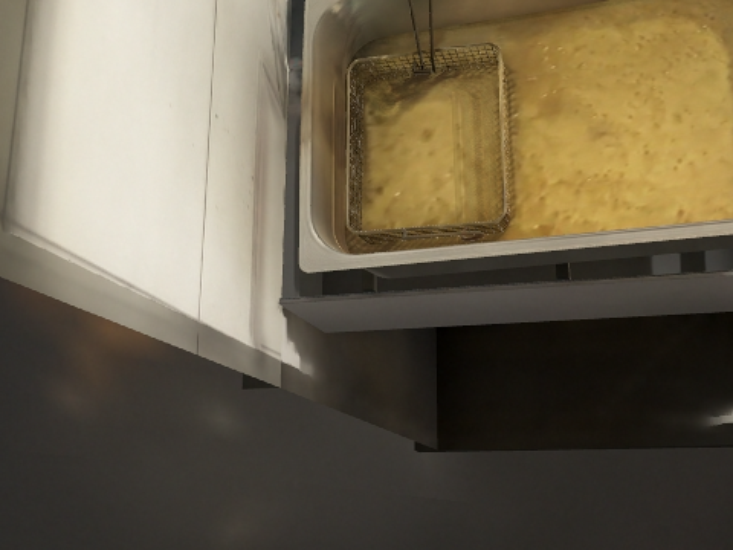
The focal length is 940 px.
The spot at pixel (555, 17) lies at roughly 1045 mm from the camera.
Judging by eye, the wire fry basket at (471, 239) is 954 mm from the camera.
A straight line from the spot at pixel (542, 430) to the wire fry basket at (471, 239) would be 1039 mm long.
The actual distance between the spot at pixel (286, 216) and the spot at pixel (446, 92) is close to 253 mm.
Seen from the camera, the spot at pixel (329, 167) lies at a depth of 1034 mm.
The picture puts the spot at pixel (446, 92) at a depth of 1062 mm.
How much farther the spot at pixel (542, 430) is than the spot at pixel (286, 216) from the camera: 737 mm.
